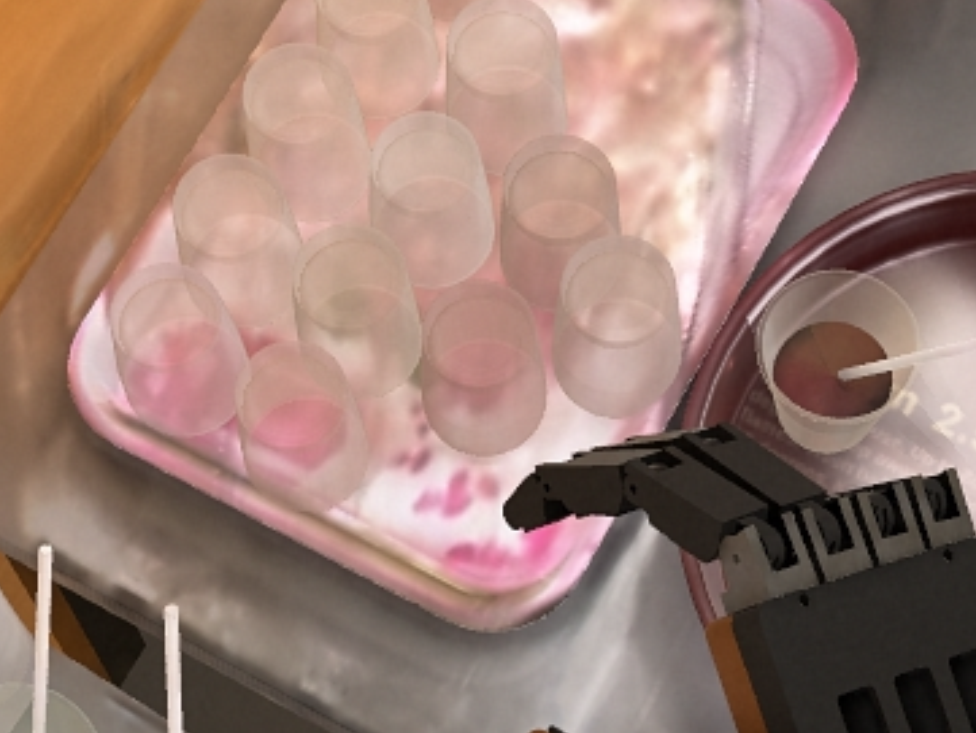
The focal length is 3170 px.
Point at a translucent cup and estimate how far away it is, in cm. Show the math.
Position in the image: (415, 193)
Edges: (370, 211), (488, 188)
Size in the image = √((488 − 370)² + (211 − 188)²) = 120 px
Physical size ≈ 5.6 cm
Distance = focal length × physical size / size in the image = 3170 × 5.6 / 120 = 147.9 cm
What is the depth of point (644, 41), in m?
1.55
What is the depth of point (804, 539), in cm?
119.0
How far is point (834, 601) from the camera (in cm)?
118.6
